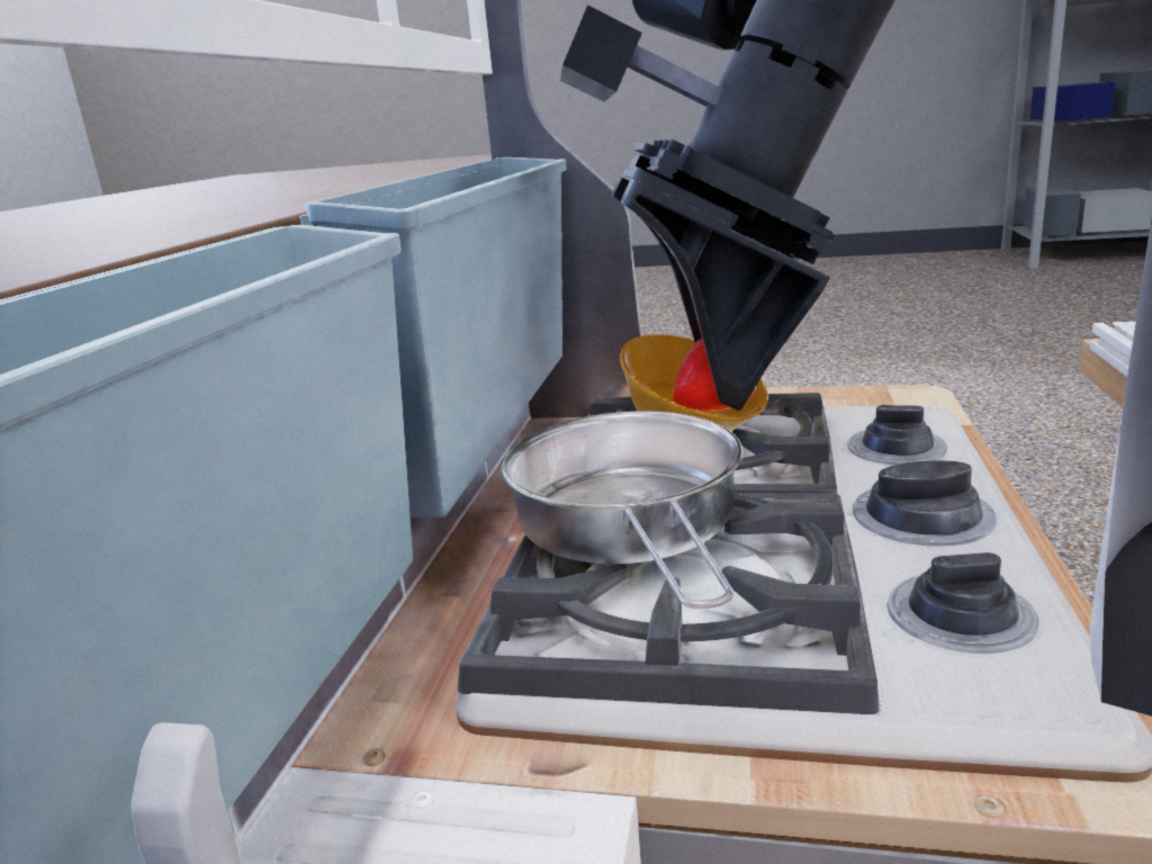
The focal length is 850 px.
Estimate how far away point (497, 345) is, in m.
0.40
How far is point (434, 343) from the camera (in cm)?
31.4
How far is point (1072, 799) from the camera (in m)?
0.24
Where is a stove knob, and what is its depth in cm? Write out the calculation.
Position in the image: (975, 603)
Endpoints: (960, 554), (966, 634)
Apparent size = √((966 - 960)² + (634 - 554)²) = 80 px
Actual size ≈ 2.8 cm
Distance = focal length · actual size / apparent size = 850 · 2.8 / 80 = 29.8 cm
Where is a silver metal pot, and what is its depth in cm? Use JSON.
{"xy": [673, 469], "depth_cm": 38.9}
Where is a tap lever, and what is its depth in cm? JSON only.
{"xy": [185, 780], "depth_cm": 13.0}
